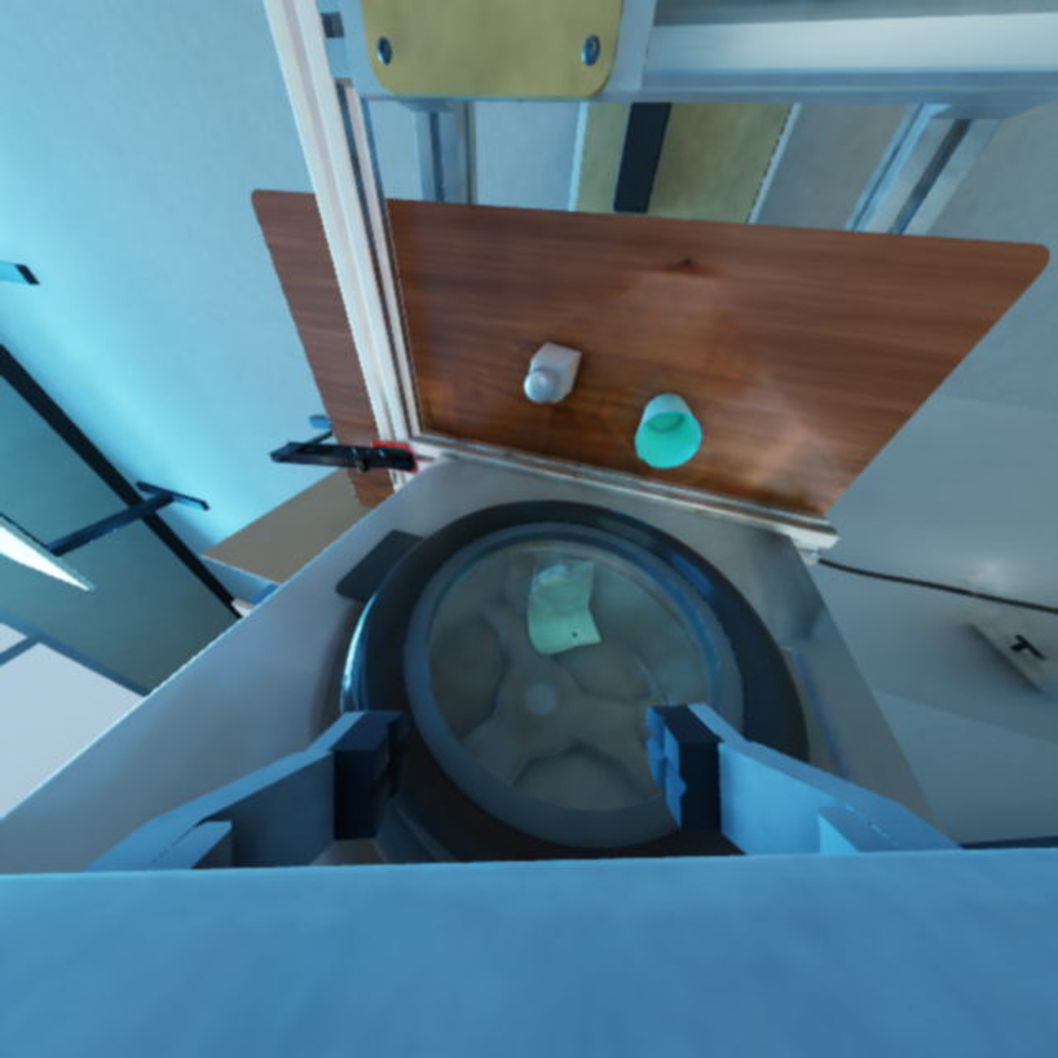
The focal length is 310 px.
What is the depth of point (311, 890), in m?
0.03
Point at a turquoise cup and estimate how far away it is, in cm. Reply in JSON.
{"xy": [663, 415], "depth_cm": 29.9}
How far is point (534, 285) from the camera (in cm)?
26.8
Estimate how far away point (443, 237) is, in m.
0.27
